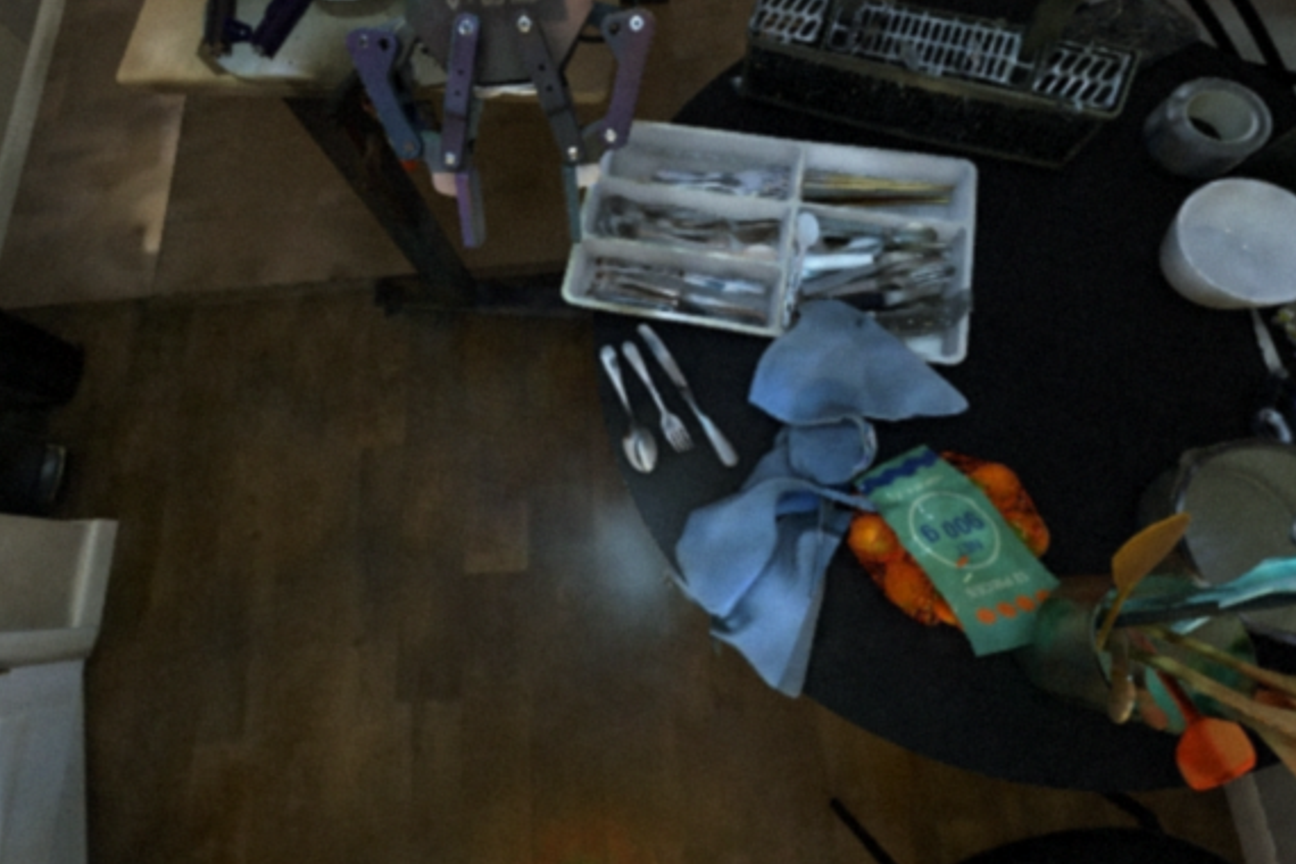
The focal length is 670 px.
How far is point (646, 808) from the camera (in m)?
1.362
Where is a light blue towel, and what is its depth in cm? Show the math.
Position in the image: (776, 605)
Edges: (711, 641), (892, 334)
Size in pixels = sqrt((892 - 711)**2 + (641 - 334)**2) = 356 px
Real size ~ 42.0 cm
Distance from the camera = focal length * real size / size in pixels = 670 * 42.0 / 356 = 79.0 cm
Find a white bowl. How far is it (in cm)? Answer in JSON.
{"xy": [1249, 239], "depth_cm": 84.3}
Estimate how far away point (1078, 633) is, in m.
0.622
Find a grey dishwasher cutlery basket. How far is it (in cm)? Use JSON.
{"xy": [837, 39], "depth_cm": 90.6}
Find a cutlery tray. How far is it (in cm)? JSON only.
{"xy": [949, 226], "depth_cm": 85.9}
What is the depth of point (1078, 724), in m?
0.717
